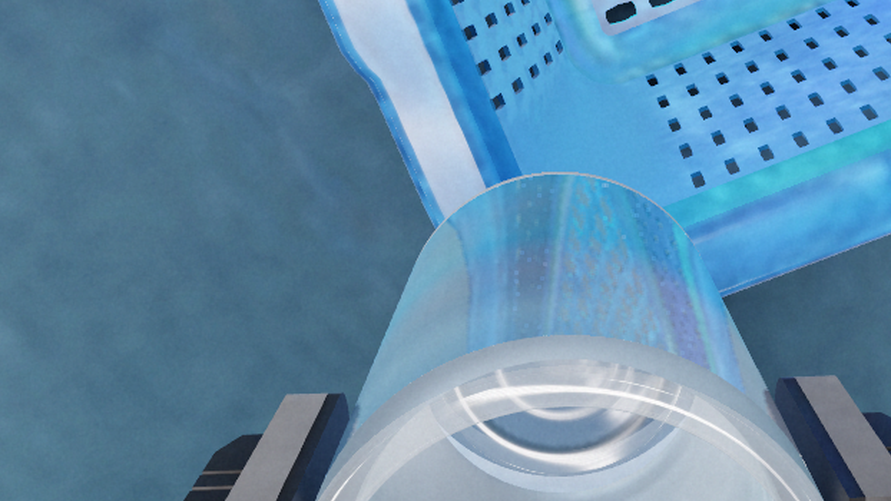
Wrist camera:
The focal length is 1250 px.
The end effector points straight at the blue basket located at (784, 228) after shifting 1.8 inches to the right and 0.3 inches up.
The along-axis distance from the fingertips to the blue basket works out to 3.8 inches.
